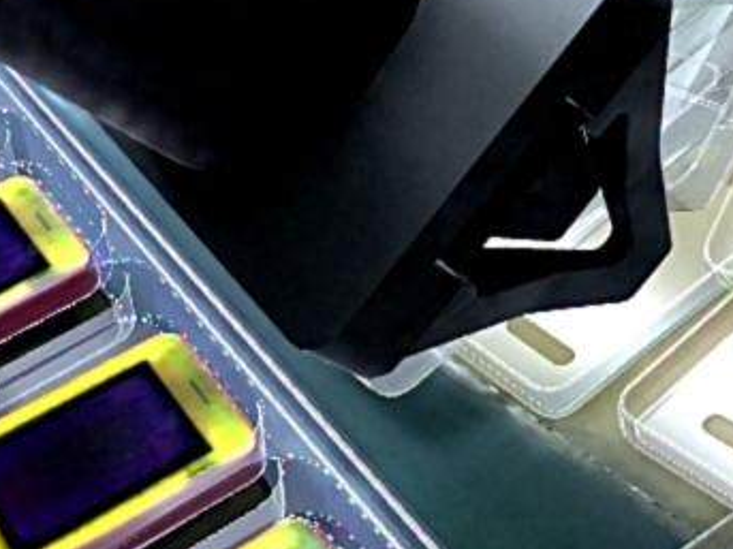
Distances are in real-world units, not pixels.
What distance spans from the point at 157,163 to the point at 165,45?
1.55 inches

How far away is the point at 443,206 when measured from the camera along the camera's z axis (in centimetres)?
18.5

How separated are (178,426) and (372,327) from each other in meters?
0.179

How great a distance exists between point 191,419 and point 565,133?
0.559ft

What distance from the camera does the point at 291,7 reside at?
0.186 meters

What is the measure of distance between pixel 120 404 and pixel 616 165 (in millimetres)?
165

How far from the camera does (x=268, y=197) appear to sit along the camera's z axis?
0.667 feet

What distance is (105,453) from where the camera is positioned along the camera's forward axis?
35.9 centimetres

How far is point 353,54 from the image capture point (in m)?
0.195

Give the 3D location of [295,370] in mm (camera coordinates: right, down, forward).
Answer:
(-19, 26, 413)

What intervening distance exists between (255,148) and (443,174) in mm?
29

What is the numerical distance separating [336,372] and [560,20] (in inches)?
9.29

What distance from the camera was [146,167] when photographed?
221 millimetres

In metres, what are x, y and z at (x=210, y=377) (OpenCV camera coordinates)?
(-0.038, 0.025, 0.371)

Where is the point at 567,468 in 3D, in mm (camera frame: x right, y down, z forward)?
(50, 48, 370)

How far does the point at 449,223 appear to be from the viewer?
0.187m

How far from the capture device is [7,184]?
442 mm

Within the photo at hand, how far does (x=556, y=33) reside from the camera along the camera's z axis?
183 millimetres
